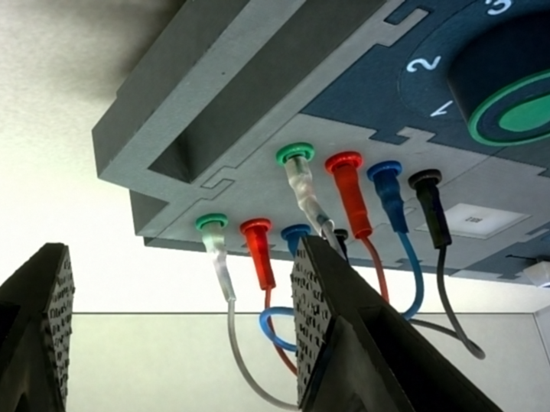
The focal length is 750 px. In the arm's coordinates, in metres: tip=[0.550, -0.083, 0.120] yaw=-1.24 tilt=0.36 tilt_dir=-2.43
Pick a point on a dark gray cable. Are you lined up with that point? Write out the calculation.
Dark gray cable: at (476, 351)
Going straight down, the gripper lands: above the image
Gap right in the image ≈ 0.115 m
Gap up in the image ≈ -0.160 m
Image right, in the arm's axes = (cos(yaw), sin(yaw)) = (cos(-1.24), sin(-1.24)) = (0.325, -0.946)
Image up, in the arm's axes = (-sin(yaw), cos(yaw)) = (0.946, 0.325)
Move = gap right × image right + gap up × image up = 0.115 × (0.325, -0.946) + (-0.160) × (0.946, 0.325) = (-0.114, -0.161) m
New position = tip + move = (0.550, -0.083) + (-0.114, -0.161) = (0.436, -0.244) m
Distance to move = √((-0.114)² + (-0.161)²) = 0.197 m
Lined up (within 0.02 m)? 0.197 ≥ 0.02, so no
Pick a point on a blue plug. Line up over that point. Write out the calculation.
Blue plug: at (385, 189)
Going straight down, the gripper lands: above the image
Gap right in the image ≈ 0.092 m
Gap up in the image ≈ -0.139 m
Image right, in the arm's axes = (cos(yaw), sin(yaw)) = (cos(-1.24), sin(-1.24)) = (0.325, -0.946)
Image up, in the arm's axes = (-sin(yaw), cos(yaw)) = (0.946, 0.325)
Move = gap right × image right + gap up × image up = 0.092 × (0.325, -0.946) + (-0.139) × (0.946, 0.325) = (-0.102, -0.132) m
New position = tip + move = (0.550, -0.083) + (-0.102, -0.132) = (0.448, -0.215) m
Distance to move = √((-0.102)² + (-0.132)²) = 0.167 m
Already lined up (within 0.02 m)? 0.167 ≥ 0.02, so no
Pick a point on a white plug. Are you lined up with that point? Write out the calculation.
White plug: at (299, 163)
Going straight down, the gripper lands: above the image
Gap right in the image ≈ 0.055 m
Gap up in the image ≈ -0.115 m
Image right, in the arm's axes = (cos(yaw), sin(yaw)) = (cos(-1.24), sin(-1.24)) = (0.325, -0.946)
Image up, in the arm's axes = (-sin(yaw), cos(yaw)) = (0.946, 0.325)
Move = gap right × image right + gap up × image up = 0.055 × (0.325, -0.946) + (-0.115) × (0.946, 0.325) = (-0.091, -0.089) m
New position = tip + move = (0.550, -0.083) + (-0.091, -0.089) = (0.459, -0.172) m
Distance to move = √((-0.091)² + (-0.089)²) = 0.127 m
Lined up (within 0.02 m)? 0.127 ≥ 0.02, so no
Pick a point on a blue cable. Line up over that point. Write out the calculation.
Blue cable: at (417, 305)
Going straight down, the gripper lands: above the image
Gap right in the image ≈ 0.090 m
Gap up in the image ≈ -0.139 m
Image right, in the arm's axes = (cos(yaw), sin(yaw)) = (cos(-1.24), sin(-1.24)) = (0.325, -0.946)
Image up, in the arm's axes = (-sin(yaw), cos(yaw)) = (0.946, 0.325)
Move = gap right × image right + gap up × image up = 0.090 × (0.325, -0.946) + (-0.139) × (0.946, 0.325) = (-0.102, -0.130) m
New position = tip + move = (0.550, -0.083) + (-0.102, -0.130) = (0.448, -0.213) m
Distance to move = √((-0.102)² + (-0.130)²) = 0.165 m
Already lined up (within 0.02 m)? 0.165 ≥ 0.02, so no
